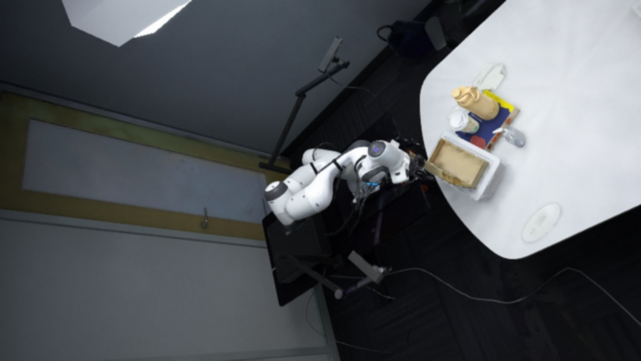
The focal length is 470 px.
Distance of point x=178, y=13 from the lens, in meters?
approximately 2.97 m

what is distance of the brown cardboard box at x=446, y=165 to the camera
Answer in meters.
approximately 2.12 m

Distance of the backpack at x=411, y=43 from the lens, in meters?
approximately 3.20 m

Judge whether point x=364, y=165 lies more than 1 m away from the camera. (Y/N)
Y

Say which is more distant from the camera: the clear pump bottle at x=515, y=135 or point x=425, y=153.
point x=425, y=153

Given point x=390, y=17 and point x=548, y=120, return the one closer to the camera.
point x=548, y=120

